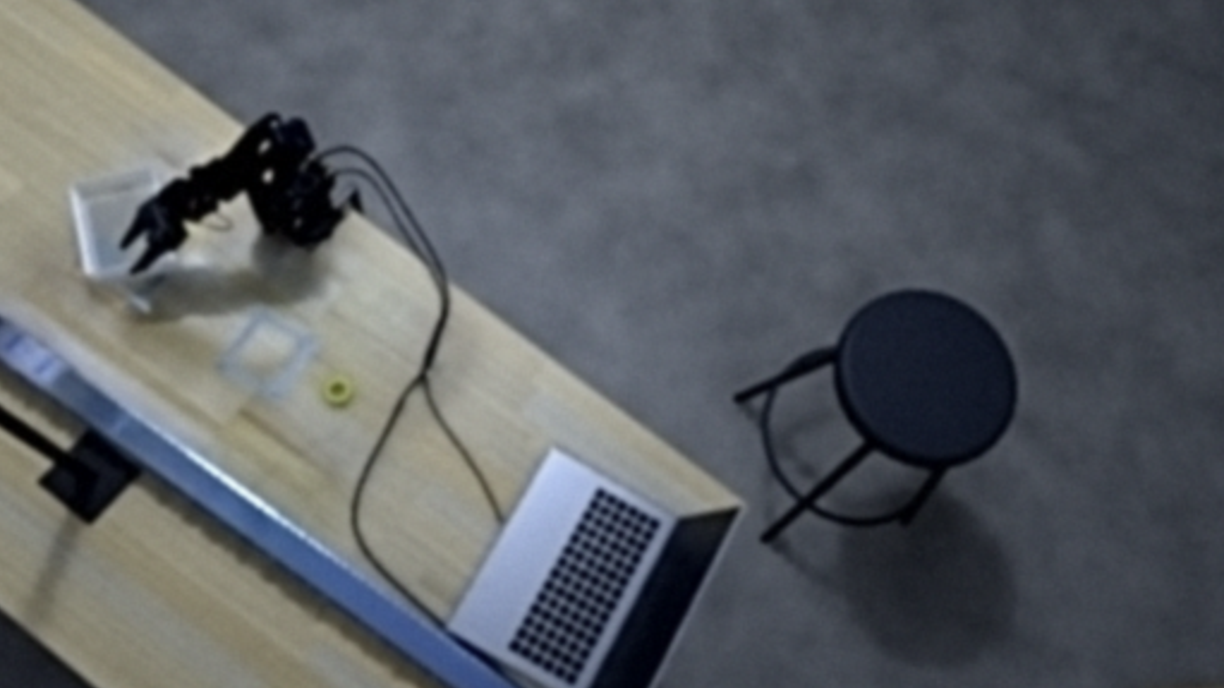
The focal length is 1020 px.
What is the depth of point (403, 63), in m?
2.596
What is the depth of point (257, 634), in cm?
137.7
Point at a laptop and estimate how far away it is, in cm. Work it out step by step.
Location: (621, 559)
Edge pixels: (537, 682), (634, 491)
Apparent size = sqrt((634 - 537)^2 + (682 - 491)^2) = 214 px
Actual size ≈ 30.2 cm
Distance from the camera = focal length * actual size / apparent size = 1020 * 30.2 / 214 = 143.9 cm
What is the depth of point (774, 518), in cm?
234.1
